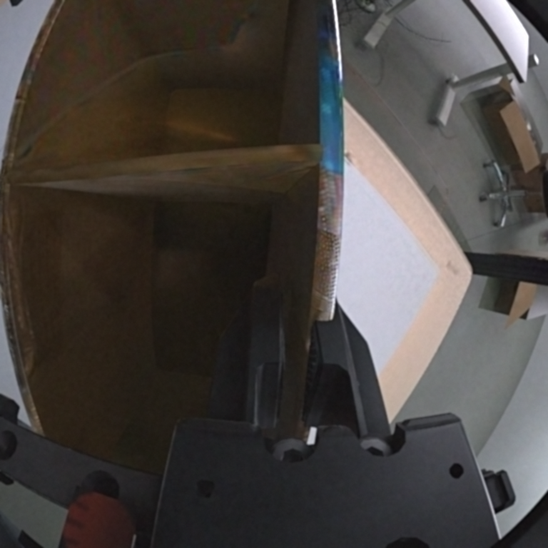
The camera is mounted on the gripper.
I'd like to know which is nearer the camera: the spot at pixel column 18, row 449 or the spot at pixel column 163, row 300.
Answer:
Checking the spot at pixel column 18, row 449 against the spot at pixel column 163, row 300, the one with less depth is the spot at pixel column 18, row 449.
Depth to the spot at pixel column 83, row 265, please.
Answer:
The camera sees the spot at pixel column 83, row 265 at a depth of 11.6cm.
Distance of the spot at pixel column 15, row 416 from the lens?
Answer:
The distance between the lens and the spot at pixel column 15, row 416 is 3.3cm.
Compute the norm of the vector from the spot at pixel column 15, row 416 to the spot at pixel column 29, row 346.
Answer:
The distance from the spot at pixel column 15, row 416 to the spot at pixel column 29, row 346 is 6.1cm.
The spot at pixel column 8, row 252 — depth?
Answer:
The range from the camera to the spot at pixel column 8, row 252 is 6.5cm.
Estimate how far the spot at pixel column 108, row 88 lies from the spot at pixel column 8, row 252 in the physical scene.
Answer:
The distance separating the spot at pixel column 8, row 252 and the spot at pixel column 108, row 88 is roughly 9.7cm.
Is the spot at pixel column 29, row 346 or is the spot at pixel column 108, row 88 the farther one from the camera?
Answer:
Of the pair the spot at pixel column 29, row 346 and the spot at pixel column 108, row 88, the one farther out is the spot at pixel column 108, row 88.
